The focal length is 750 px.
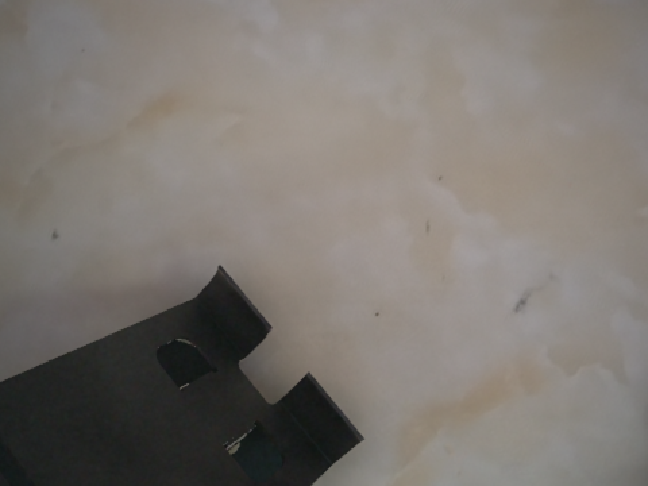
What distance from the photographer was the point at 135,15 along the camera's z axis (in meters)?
0.247

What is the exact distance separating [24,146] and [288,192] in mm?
85

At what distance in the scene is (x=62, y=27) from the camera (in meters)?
0.246

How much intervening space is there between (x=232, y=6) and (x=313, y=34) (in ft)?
0.094

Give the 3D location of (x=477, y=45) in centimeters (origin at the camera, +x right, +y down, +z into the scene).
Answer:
(5.0, -6.5, 24.7)

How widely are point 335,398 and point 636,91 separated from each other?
13.8cm

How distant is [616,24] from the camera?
9.80 inches

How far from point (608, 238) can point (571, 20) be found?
2.90 inches

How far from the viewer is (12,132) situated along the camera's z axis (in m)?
0.238

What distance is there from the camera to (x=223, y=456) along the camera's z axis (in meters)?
0.176

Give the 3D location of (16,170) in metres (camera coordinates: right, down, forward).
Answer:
(-0.097, -0.023, 0.236)

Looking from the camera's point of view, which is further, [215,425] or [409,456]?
[409,456]

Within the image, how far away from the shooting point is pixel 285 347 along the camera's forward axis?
0.226 meters

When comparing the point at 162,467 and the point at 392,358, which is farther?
the point at 392,358

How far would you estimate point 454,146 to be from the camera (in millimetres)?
239

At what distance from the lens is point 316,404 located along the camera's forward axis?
19.5 cm

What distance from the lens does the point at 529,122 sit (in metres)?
0.241

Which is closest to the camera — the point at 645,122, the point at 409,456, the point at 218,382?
the point at 218,382

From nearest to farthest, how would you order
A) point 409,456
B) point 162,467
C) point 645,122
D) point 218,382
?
point 162,467 → point 218,382 → point 409,456 → point 645,122

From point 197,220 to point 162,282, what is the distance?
22 millimetres

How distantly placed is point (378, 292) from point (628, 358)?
7.8cm

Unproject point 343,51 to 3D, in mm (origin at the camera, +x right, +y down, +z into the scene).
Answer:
(6, -62, 245)

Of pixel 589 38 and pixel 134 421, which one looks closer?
pixel 134 421
